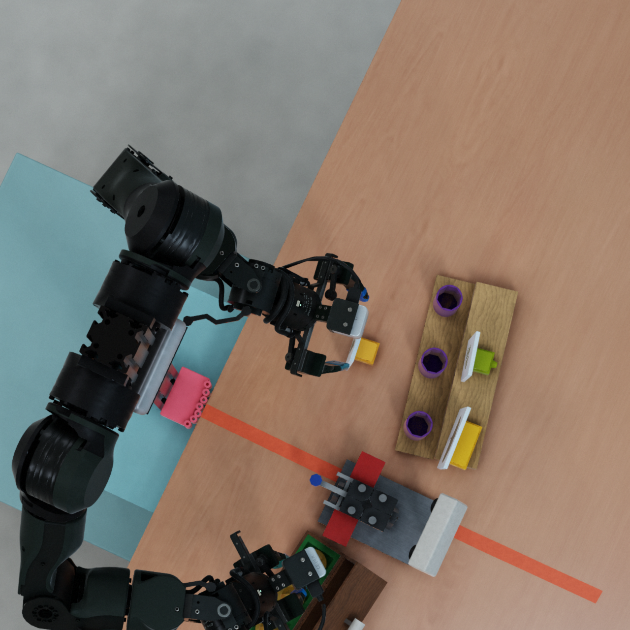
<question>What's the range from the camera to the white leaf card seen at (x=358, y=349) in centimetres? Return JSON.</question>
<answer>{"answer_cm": 284}</answer>
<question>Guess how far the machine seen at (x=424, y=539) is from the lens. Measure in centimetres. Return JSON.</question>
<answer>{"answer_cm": 265}</answer>
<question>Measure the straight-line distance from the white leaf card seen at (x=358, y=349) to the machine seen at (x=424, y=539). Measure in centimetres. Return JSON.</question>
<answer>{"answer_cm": 32}</answer>
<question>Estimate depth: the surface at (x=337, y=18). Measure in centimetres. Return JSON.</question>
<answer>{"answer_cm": 369}</answer>
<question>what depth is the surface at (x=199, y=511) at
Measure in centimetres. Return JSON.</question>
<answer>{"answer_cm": 284}</answer>
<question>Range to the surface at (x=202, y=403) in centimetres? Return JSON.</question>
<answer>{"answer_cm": 287}</answer>
